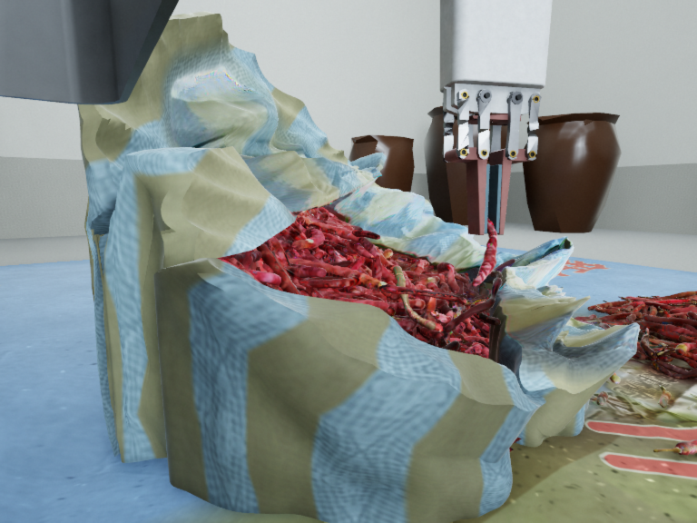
Guess how far the surface at (322,137) is from the lens. Report lengths in cm.
Answer: 56.4 centimeters
What's the depth to the surface at (664,274) (cm)?
Answer: 99.5 centimeters
Using depth, how far is the surface at (664,274) from the surface at (322,137) (cm)?
Answer: 93.6 centimeters
Compute the depth of the surface at (223,337) in camera coordinates. Report lengths in cm.
Answer: 22.1 centimeters
Guess how far the surface at (289,251) is from the lens. Report lengths in cm.
Answer: 40.4 centimeters
Is it the surface at (622,429) or the surface at (83,282) that's farther from the camera?
Answer: the surface at (83,282)
What depth would a depth sensor at the camera report for the surface at (23,412) (cm)?
Answer: 36.0 centimeters
